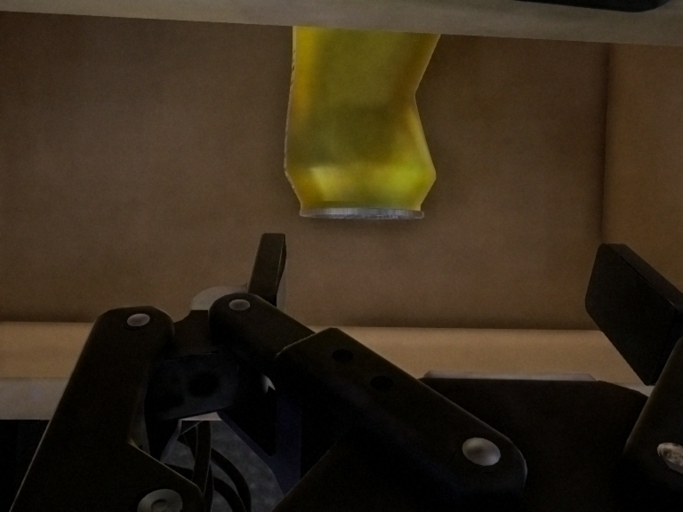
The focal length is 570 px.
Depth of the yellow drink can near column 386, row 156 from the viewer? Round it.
22 centimeters.
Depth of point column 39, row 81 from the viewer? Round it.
27 centimeters.
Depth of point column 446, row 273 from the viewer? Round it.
29 centimeters.
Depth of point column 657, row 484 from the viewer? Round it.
7 centimeters.
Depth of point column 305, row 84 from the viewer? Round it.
23 centimeters.
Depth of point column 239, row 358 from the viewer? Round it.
11 centimeters.
